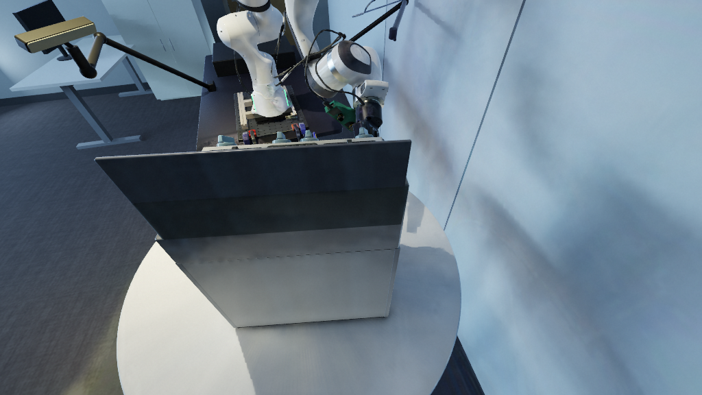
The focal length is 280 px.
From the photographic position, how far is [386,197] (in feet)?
1.22

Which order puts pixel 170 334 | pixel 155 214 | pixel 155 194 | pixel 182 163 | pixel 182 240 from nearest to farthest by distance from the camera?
1. pixel 182 163
2. pixel 155 194
3. pixel 155 214
4. pixel 182 240
5. pixel 170 334

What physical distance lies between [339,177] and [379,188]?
56mm

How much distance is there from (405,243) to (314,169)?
1.851 feet

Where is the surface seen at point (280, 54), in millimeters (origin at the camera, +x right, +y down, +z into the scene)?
(-430, -867, 1674)

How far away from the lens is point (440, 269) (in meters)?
0.77

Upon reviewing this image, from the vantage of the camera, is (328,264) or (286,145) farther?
(286,145)

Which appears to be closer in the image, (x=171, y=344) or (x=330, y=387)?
(x=330, y=387)

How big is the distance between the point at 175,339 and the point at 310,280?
15.96 inches

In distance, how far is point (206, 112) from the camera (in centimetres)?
135.7

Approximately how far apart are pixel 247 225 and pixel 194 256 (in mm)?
126

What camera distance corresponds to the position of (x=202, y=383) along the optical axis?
590mm

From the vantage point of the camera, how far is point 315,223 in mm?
401

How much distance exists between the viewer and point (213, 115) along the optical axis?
133.8 cm

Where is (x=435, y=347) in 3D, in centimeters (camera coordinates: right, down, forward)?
(19.3, 34.1, 62.8)

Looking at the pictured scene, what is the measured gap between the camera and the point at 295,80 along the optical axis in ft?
5.27

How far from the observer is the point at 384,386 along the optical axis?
1.897ft

